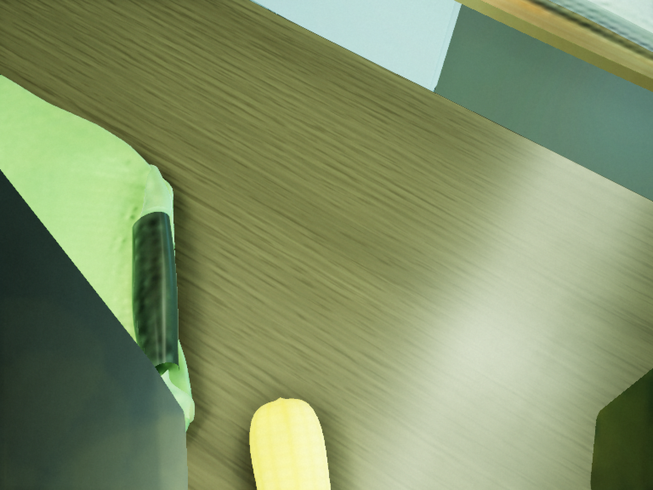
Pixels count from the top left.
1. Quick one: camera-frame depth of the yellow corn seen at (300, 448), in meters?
0.159 metres
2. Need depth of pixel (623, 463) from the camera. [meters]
0.082 metres
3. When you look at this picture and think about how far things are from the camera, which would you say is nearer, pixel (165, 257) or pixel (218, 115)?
Pixel (165, 257)
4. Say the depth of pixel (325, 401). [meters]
0.183 metres
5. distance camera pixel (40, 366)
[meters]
0.048 metres
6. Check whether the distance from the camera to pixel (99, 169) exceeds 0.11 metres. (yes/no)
Yes
